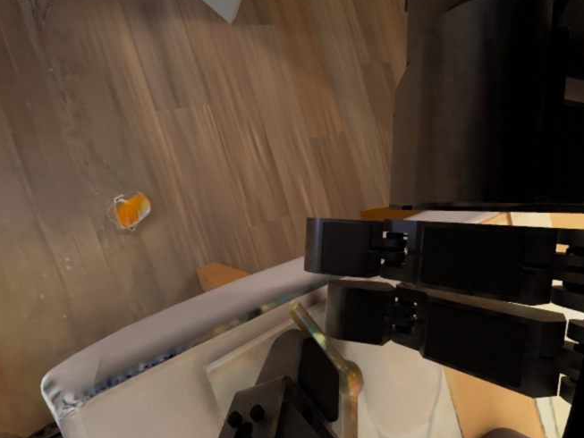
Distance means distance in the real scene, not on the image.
pixel (154, 13) to pixel (194, 206) straight line: 669 millimeters.
pixel (157, 400) to pixel (286, 56) straight line: 1307 millimeters.
pixel (339, 20) to pixel (343, 50) straight line: 136 millimeters.
camera range to pixel (194, 206): 990 millimeters.
